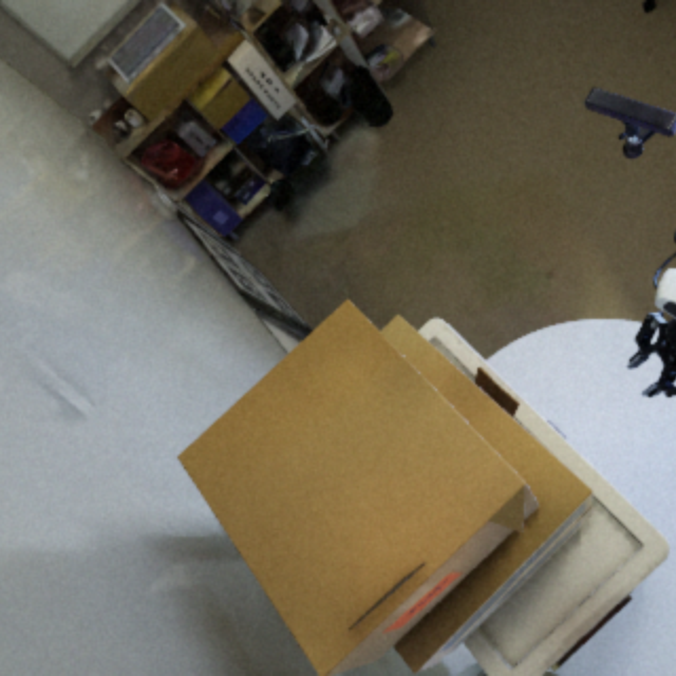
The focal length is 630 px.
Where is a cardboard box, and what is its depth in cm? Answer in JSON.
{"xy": [379, 524], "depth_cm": 55.7}
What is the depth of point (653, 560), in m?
0.802
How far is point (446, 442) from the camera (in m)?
0.566
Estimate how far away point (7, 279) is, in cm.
95.1
